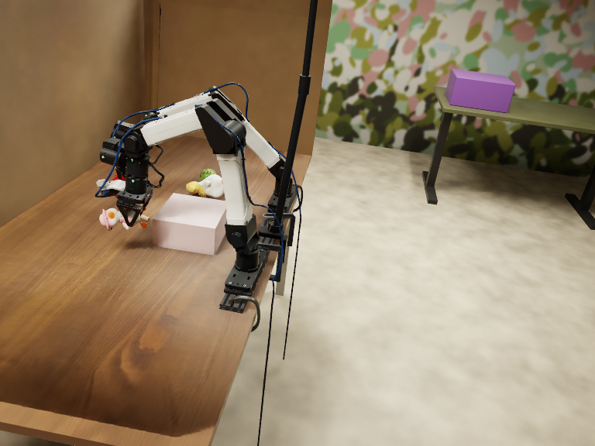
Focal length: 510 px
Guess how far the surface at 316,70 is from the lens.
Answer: 2.17 m
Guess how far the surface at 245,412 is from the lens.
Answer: 1.93 m
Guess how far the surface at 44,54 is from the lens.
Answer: 1.58 m
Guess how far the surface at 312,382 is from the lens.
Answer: 2.10 m
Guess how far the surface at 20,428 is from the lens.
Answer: 0.94 m
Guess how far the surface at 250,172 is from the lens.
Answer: 2.10 m
